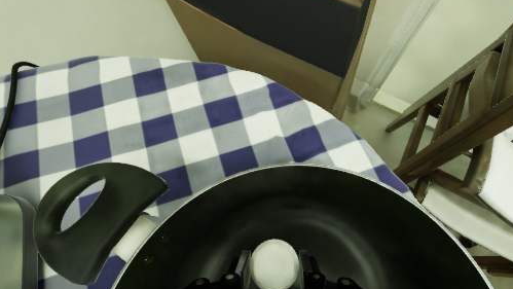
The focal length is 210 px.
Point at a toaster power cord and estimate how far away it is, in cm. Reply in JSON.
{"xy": [8, 112], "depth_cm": 27.5}
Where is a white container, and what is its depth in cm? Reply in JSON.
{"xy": [268, 260], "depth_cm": 14.4}
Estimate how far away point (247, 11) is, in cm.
44.9
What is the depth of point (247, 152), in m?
0.261
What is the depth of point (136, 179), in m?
0.144
